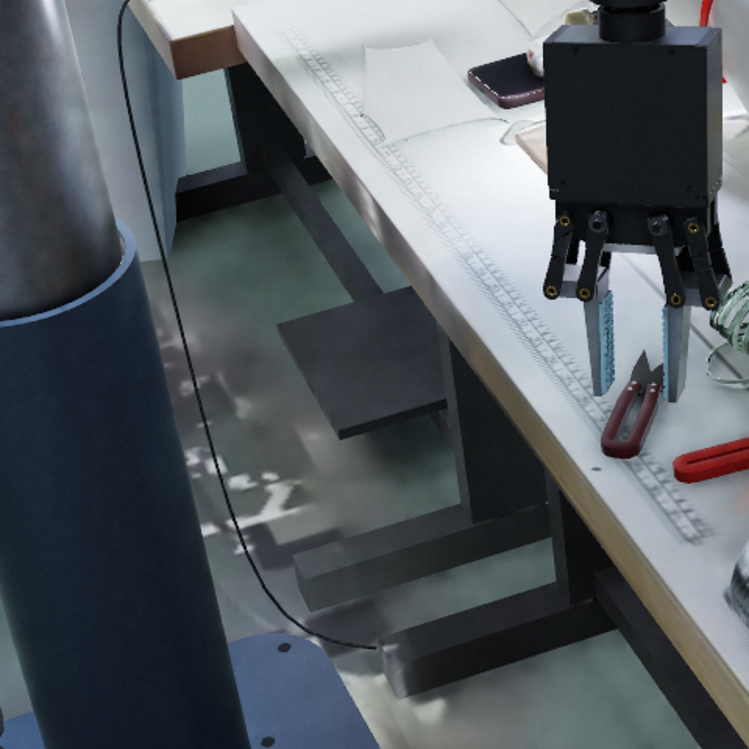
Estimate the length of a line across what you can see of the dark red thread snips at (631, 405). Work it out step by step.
Actual size ~ 2.6 cm
Edges: (616, 399), (655, 415)
Size in the image = sqrt((655 - 616)**2 + (415 - 399)**2) = 42 px
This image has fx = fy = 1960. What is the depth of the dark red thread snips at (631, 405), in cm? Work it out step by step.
Distance = focal length * actual size / size in the image = 1960 * 2.6 / 42 = 121.3 cm
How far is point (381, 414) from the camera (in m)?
2.416
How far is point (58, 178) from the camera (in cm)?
122.5
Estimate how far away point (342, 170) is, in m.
1.533
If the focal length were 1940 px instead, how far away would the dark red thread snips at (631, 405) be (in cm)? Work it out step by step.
Distance = focal length * actual size / size in the image = 1940 * 2.6 / 42 = 120.1 cm
